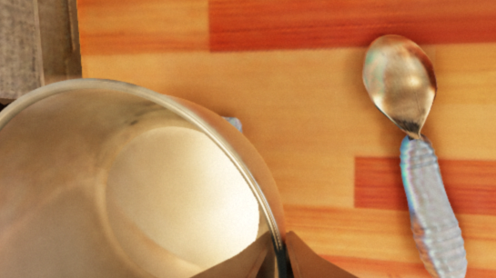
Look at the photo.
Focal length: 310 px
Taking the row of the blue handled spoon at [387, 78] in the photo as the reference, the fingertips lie below it.
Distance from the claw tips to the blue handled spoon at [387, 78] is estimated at 3.5 inches.
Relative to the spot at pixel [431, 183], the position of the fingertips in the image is lower.
